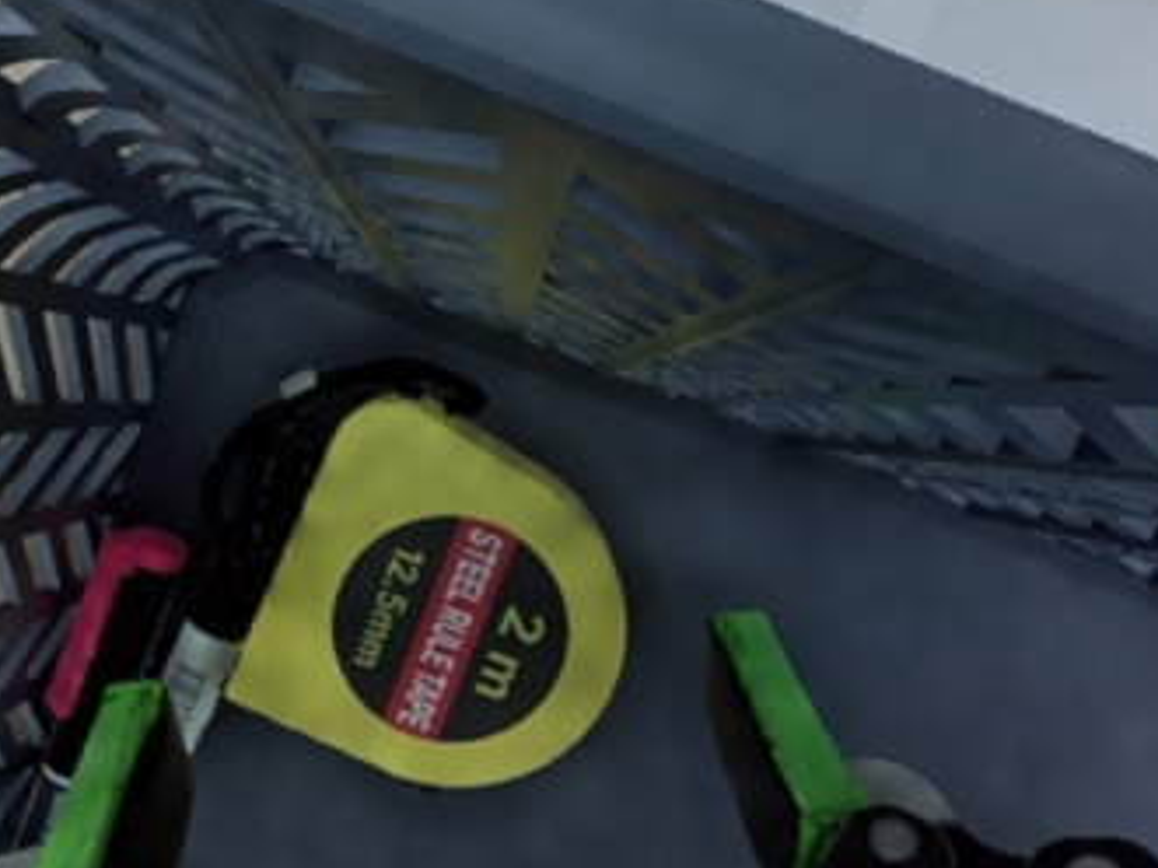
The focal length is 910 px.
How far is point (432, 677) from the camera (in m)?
0.146
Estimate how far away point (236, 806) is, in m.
0.174
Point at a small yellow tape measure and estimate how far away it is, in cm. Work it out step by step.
Pixel: (449, 659)
Edge pixels: (392, 357), (436, 793)
Apparent span = sqrt((436 - 392)^2 + (793 - 357)^2) = 438 px
Real span: about 7.2 cm
Depth = focal length * real span / apparent span = 910 * 7.2 / 438 = 15.0 cm
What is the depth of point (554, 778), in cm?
17.0
